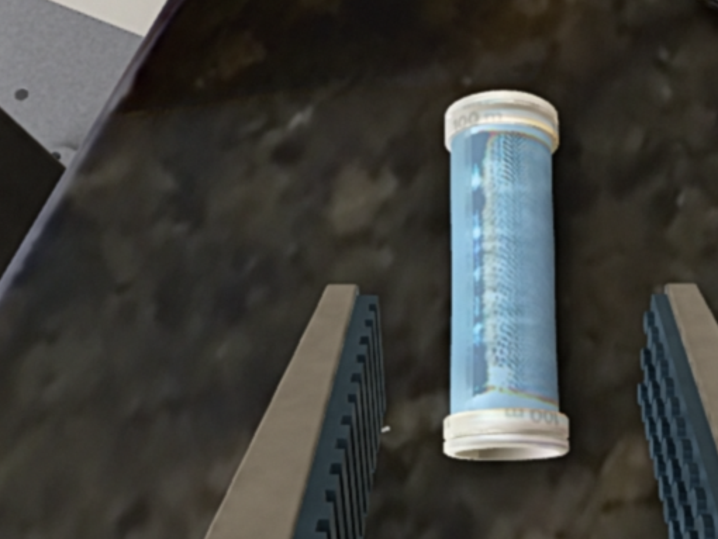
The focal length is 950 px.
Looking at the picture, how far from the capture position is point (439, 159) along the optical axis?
18.2cm

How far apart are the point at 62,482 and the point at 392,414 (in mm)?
58

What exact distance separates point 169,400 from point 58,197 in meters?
0.046

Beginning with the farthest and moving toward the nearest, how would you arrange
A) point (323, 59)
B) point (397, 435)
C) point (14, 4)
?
point (14, 4), point (323, 59), point (397, 435)

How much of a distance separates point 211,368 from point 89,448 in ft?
0.081

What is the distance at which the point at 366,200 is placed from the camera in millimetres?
181

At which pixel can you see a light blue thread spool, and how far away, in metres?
(504,384), 0.148 metres

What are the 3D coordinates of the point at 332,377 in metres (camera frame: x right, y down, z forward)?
(-0.003, 0.013, 0.115)

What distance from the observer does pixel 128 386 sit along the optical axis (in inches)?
6.96

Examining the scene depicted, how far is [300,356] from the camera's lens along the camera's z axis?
119mm

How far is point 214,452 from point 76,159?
0.063 m

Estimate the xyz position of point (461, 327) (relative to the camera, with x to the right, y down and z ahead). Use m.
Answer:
(0.017, 0.009, 0.155)

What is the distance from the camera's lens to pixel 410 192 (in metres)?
0.181

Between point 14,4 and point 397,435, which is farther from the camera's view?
point 14,4

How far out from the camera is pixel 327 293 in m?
0.133

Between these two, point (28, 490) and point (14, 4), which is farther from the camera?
point (14, 4)

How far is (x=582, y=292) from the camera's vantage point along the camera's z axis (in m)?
0.170

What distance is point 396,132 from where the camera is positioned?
0.606 ft
